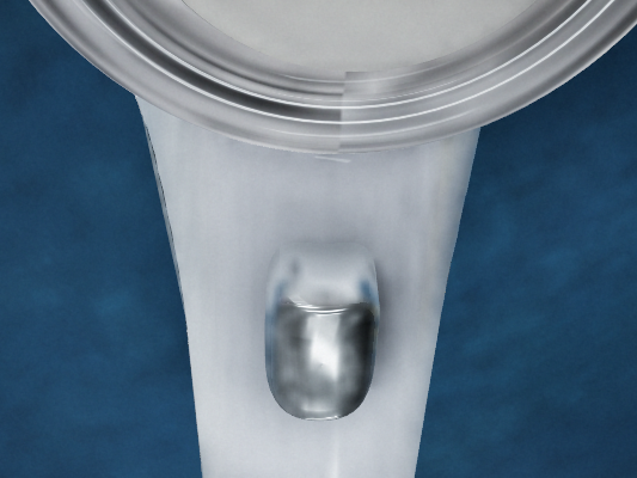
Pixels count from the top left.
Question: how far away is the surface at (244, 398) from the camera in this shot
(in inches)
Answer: 4.0 inches

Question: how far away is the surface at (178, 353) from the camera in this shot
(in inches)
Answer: 8.6 inches

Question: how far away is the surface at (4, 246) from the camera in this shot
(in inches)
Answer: 7.7 inches

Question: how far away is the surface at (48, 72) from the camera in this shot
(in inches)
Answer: 6.7 inches

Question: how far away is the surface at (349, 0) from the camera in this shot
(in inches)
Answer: 2.1 inches

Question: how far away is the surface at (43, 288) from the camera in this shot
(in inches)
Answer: 8.0 inches

